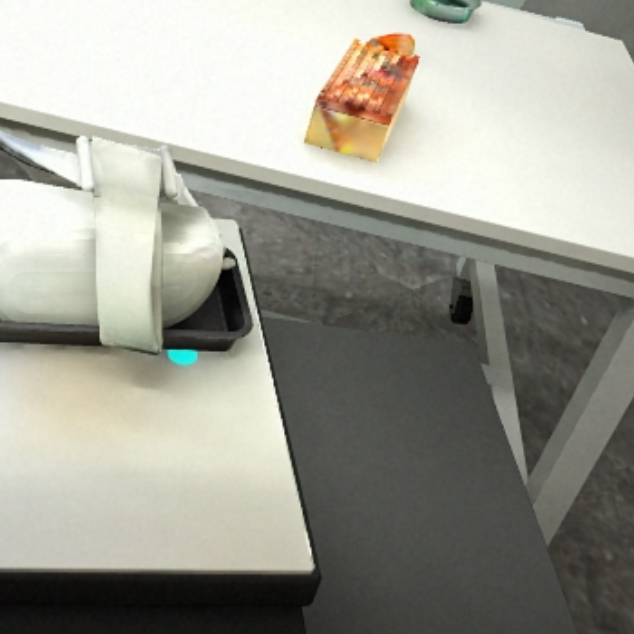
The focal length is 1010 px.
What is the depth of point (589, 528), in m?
1.937
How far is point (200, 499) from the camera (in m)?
0.669
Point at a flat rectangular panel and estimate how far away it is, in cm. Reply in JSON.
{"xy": [187, 441], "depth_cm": 70.9}
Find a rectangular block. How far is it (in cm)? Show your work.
Pixel: (386, 73)
Edges: (333, 71), (405, 91)
Span in pixels = sqrt((405 - 333)**2 + (91 - 71)**2) = 75 px
Real span ~ 10.1 cm
Distance from the camera = focal length * real span / span in pixels = 1010 * 10.1 / 75 = 136.0 cm
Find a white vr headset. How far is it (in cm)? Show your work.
Pixel: (20, 250)
Edges: (77, 324), (107, 141)
Span in pixels = sqrt((107 - 77)**2 + (324 - 141)**2) = 185 px
Real span ~ 13.8 cm
Distance from the camera = focal length * real span / span in pixels = 1010 * 13.8 / 185 = 75.3 cm
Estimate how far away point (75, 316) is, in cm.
74.7
